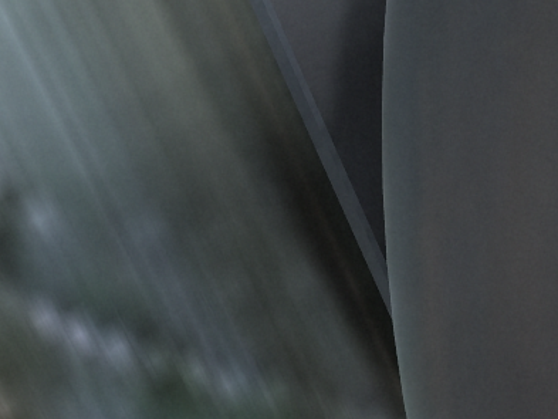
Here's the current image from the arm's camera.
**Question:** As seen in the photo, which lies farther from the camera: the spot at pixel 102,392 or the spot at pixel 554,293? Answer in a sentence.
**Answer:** That would be the spot at pixel 102,392.

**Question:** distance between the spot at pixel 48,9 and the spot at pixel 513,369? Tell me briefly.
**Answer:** Roughly 9.4 centimeters in a straight line.

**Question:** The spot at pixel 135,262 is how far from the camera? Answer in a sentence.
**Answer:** The spot at pixel 135,262 sits about 18.2 centimeters away.

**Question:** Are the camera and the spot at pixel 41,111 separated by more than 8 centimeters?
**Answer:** yes

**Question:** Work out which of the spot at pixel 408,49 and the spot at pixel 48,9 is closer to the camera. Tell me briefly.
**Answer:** The spot at pixel 408,49, it seems.

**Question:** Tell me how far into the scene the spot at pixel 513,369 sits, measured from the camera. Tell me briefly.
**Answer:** About 11.1 centimeters from the camera.

